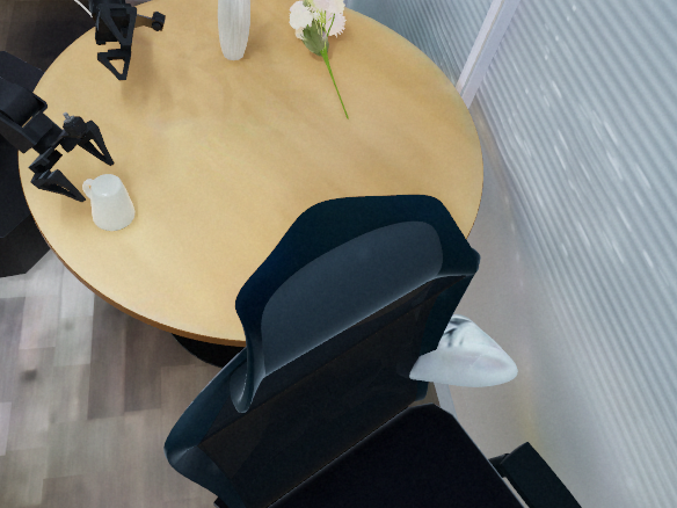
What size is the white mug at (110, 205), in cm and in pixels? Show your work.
Actual size ≈ 10.8 cm
Opposite edges: (100, 175), (118, 229)
Size in the image = √((118 - 100)² + (229 - 175)²) = 57 px
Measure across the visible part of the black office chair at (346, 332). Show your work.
Actual size ≈ 45.1 cm
Opposite edges: (163, 447), (477, 251)
Size in the image = √((477 - 163)² + (447 - 251)²) = 370 px
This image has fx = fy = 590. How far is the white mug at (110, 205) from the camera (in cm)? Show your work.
Distance from the camera = focal length × actual size / size in the image = 590 × 10.8 / 57 = 111.8 cm
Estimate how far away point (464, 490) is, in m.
1.00
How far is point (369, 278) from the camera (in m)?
0.70
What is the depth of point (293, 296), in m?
0.66
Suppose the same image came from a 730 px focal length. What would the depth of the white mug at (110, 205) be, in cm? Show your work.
Distance from the camera = focal length × actual size / size in the image = 730 × 10.8 / 57 = 138.3 cm
